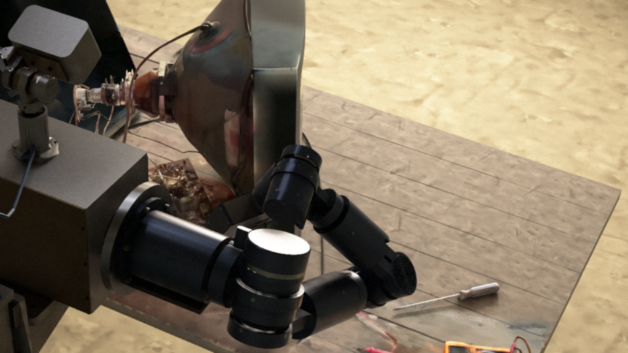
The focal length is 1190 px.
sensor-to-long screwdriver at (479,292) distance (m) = 2.28
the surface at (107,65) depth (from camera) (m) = 2.74
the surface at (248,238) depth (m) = 1.68
